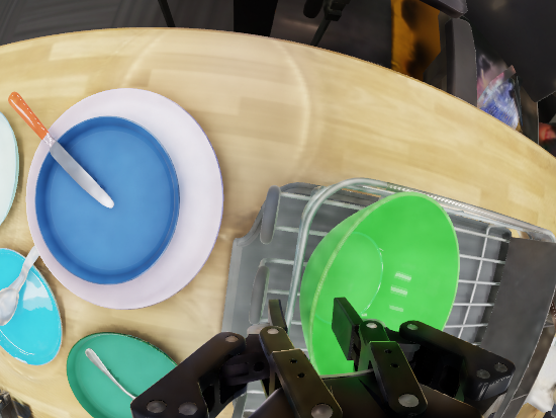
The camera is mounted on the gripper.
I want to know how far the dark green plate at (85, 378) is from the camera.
0.287 meters
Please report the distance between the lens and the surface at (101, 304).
0.272 meters
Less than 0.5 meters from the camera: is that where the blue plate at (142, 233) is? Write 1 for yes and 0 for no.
1
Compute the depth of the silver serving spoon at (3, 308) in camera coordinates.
0.259 meters
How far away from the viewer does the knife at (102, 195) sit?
0.277 meters
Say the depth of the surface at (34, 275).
0.272 meters
